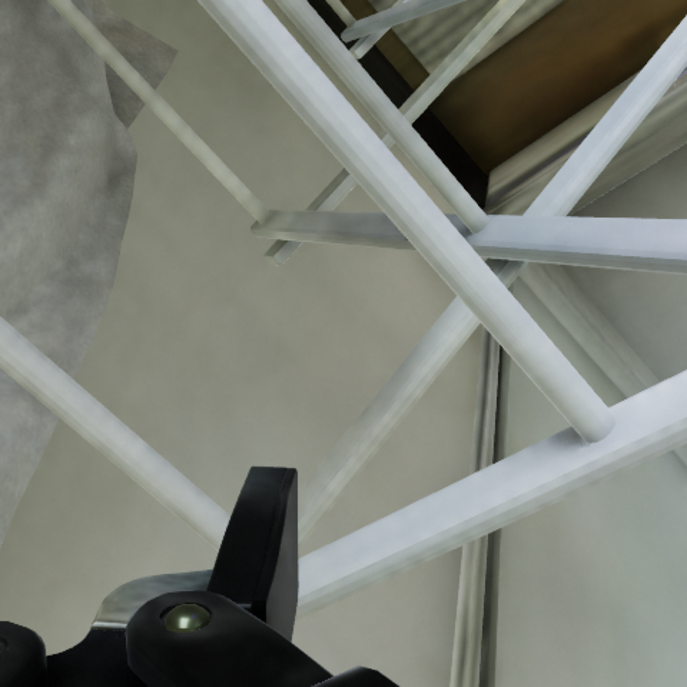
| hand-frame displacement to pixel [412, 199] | 2.5 centimeters left / 3.1 centimeters up / 8.2 centimeters forward |
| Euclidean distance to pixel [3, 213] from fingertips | 42.7 centimeters |
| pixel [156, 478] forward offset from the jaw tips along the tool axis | 11.6 centimeters |
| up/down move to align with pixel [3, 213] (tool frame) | 2.7 centimeters down |
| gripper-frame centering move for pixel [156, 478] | 9.4 centimeters left / 5.0 centimeters down |
